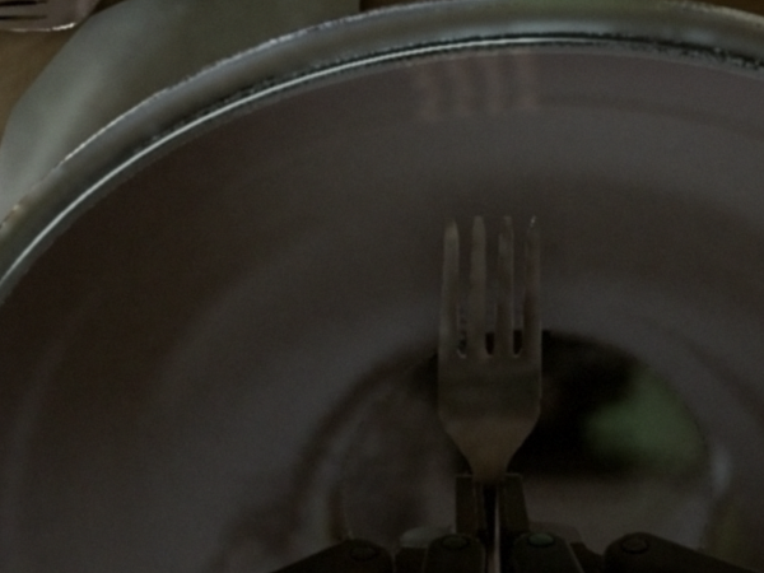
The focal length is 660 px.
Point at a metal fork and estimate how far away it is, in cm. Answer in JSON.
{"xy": [469, 389], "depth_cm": 16.4}
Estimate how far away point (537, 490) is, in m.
0.205
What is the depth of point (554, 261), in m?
0.190
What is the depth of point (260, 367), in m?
0.185
